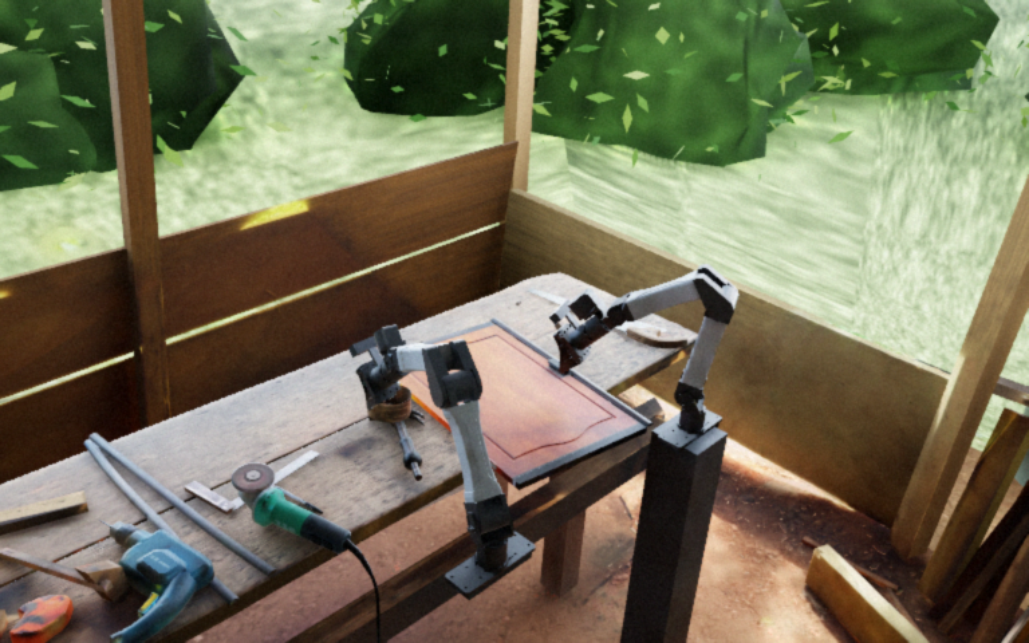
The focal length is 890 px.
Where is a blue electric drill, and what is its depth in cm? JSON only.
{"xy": [156, 569], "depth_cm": 167.8}
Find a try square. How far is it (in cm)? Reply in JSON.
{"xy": [201, 490], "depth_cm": 196.3}
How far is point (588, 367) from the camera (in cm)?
255.0
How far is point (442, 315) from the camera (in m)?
2.789
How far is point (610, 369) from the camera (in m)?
2.549
